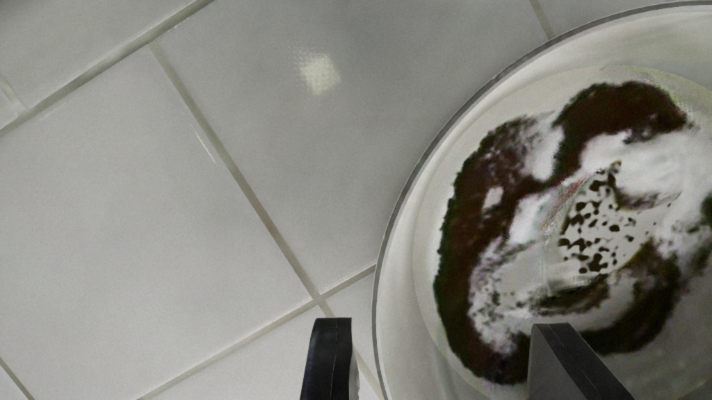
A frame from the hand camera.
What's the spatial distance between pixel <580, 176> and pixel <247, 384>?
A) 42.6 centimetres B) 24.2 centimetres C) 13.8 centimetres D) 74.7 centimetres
C) 13.8 centimetres

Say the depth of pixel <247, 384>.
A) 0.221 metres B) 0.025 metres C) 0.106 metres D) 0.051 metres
A) 0.221 metres

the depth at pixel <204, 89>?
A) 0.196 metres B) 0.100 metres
A) 0.196 metres

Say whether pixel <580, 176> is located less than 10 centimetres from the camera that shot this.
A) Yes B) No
B) No

